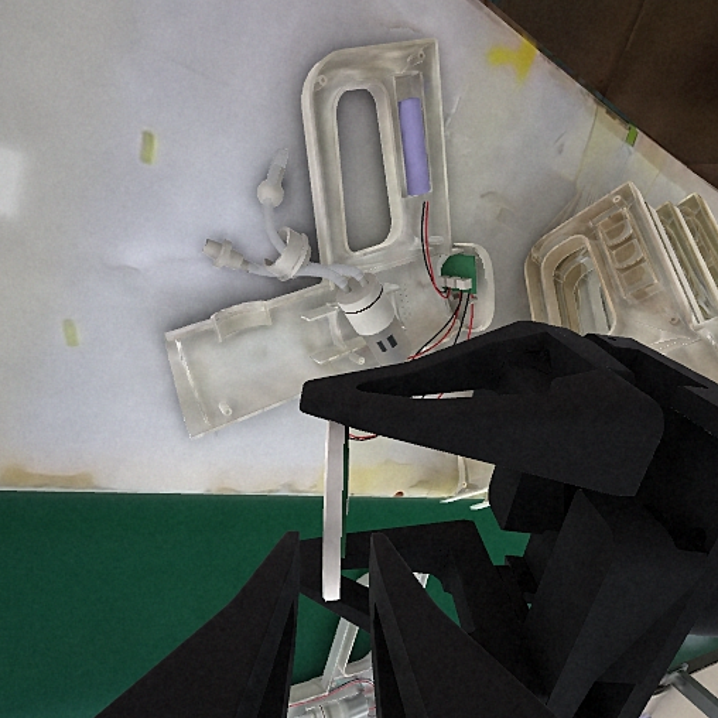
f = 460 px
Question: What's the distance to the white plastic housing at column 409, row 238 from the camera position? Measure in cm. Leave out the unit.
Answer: 30.7

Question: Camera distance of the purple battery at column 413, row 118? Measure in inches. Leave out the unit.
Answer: 10.6

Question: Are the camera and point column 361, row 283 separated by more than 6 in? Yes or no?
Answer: yes

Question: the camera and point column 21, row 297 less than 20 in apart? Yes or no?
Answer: yes

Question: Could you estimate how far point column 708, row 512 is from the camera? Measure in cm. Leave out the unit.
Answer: 10.9

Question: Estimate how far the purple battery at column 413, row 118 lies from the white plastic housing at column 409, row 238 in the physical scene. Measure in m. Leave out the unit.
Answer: 0.069

